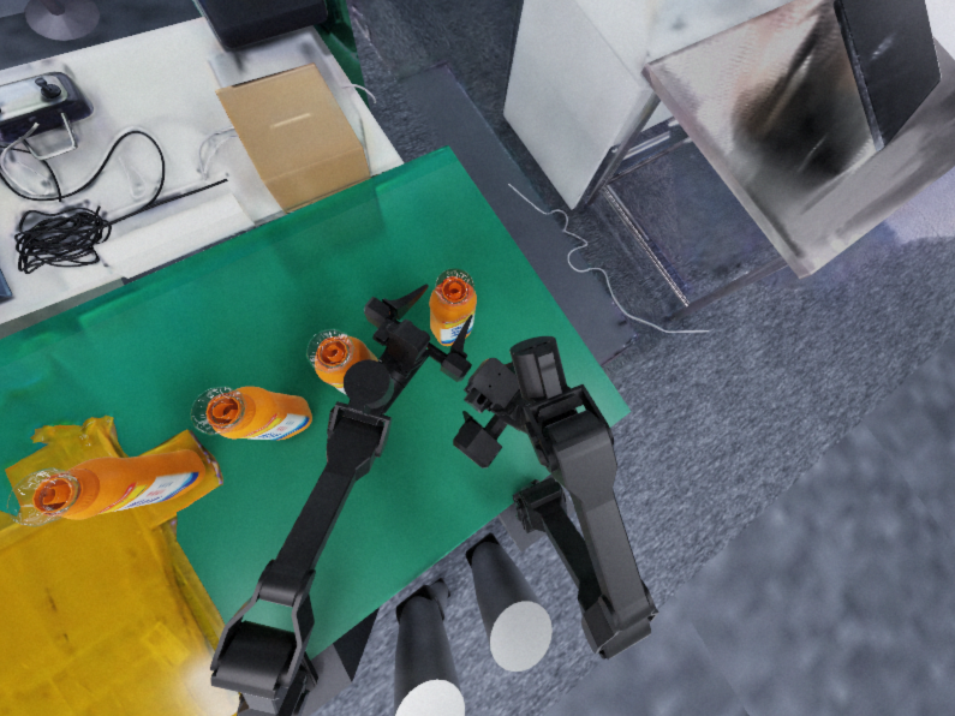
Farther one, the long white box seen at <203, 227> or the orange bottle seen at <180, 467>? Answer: the long white box
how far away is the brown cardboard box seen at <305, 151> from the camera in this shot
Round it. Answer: roughly 87 cm
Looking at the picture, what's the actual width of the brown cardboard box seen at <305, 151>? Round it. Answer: roughly 21 cm
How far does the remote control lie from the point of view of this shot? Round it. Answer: roughly 89 cm
